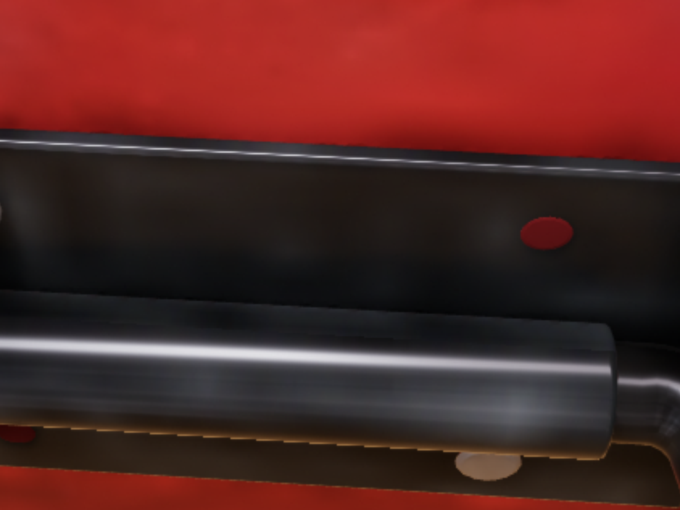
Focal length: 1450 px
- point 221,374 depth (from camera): 11.4cm.
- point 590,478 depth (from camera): 13.9cm.
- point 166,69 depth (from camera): 10.0cm.
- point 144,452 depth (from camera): 13.8cm.
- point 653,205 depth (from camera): 10.8cm.
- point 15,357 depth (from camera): 11.3cm.
